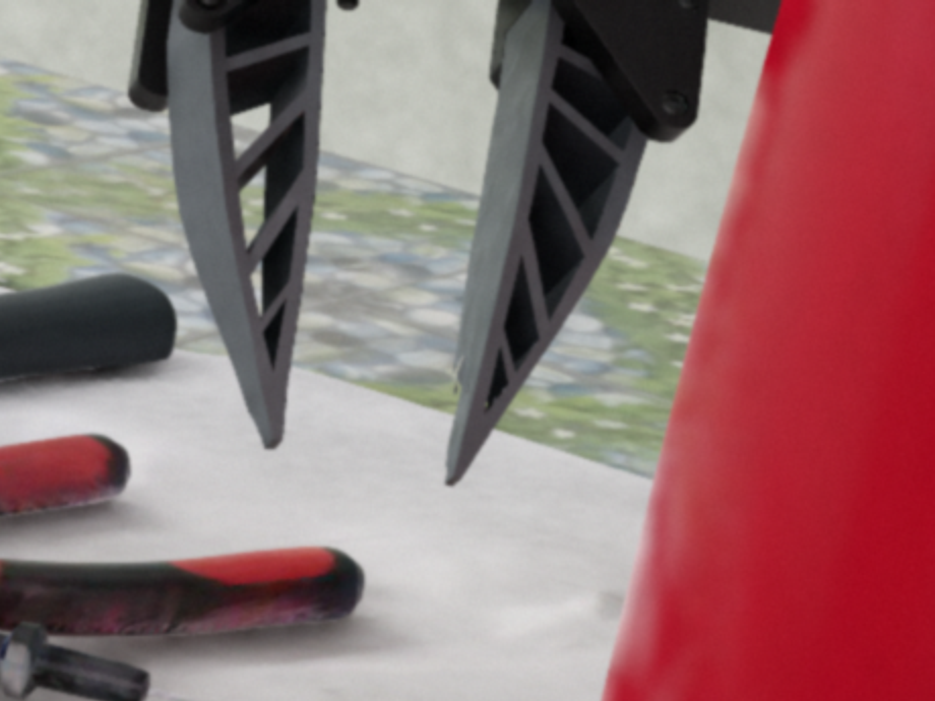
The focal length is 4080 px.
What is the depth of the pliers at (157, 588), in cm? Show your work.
True size ≈ 1.4 cm
Endpoints: (157, 561), (159, 635)
Apparent size = sqrt((159 - 157)^2 + (635 - 561)^2) = 74 px
Depth = focal length * true size / apparent size = 4080 * 1.4 / 74 = 77.2 cm
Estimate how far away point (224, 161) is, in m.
0.595
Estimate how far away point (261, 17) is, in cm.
61.3
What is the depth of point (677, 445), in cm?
47.3
